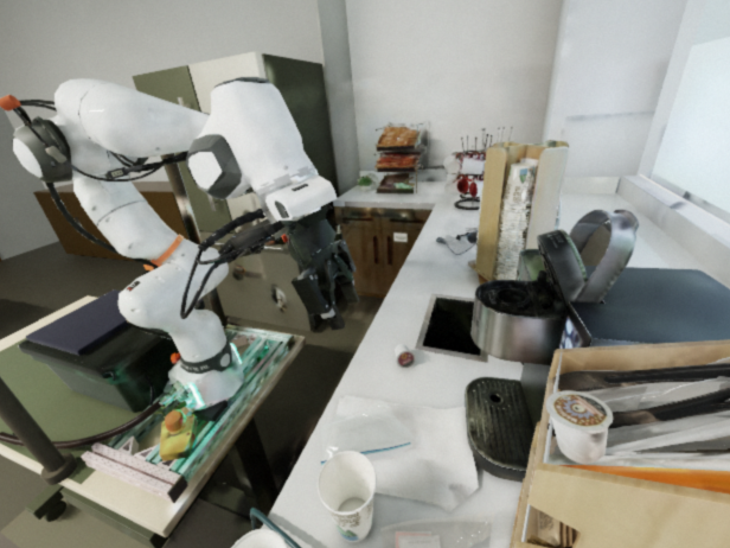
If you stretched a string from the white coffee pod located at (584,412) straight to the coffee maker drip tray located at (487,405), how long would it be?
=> Estimated: 39.2 cm.
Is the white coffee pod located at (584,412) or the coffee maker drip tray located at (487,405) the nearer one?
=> Should be the white coffee pod.
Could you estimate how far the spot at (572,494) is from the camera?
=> Somewhere near 27.0 cm.
